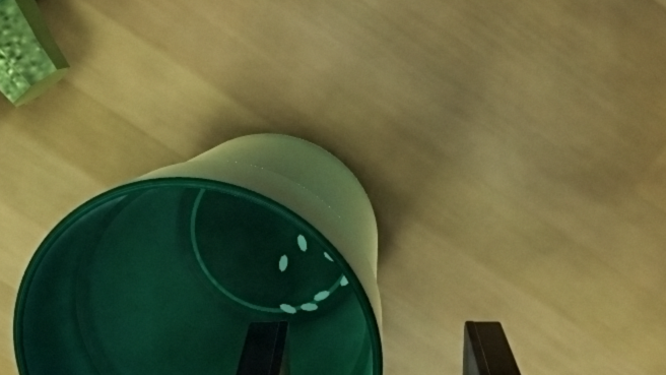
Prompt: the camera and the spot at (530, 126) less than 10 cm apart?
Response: nope

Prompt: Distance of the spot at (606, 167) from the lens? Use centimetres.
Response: That's 24.8 cm.

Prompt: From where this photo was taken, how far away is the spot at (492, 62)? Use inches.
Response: The camera is 9.6 in from the spot at (492, 62).

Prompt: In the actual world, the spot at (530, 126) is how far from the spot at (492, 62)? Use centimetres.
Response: It's about 2.0 cm.

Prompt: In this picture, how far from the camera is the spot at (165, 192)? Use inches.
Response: Somewhere near 9.5 in.

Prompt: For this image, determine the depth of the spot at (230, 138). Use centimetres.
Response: Around 26.0 cm.

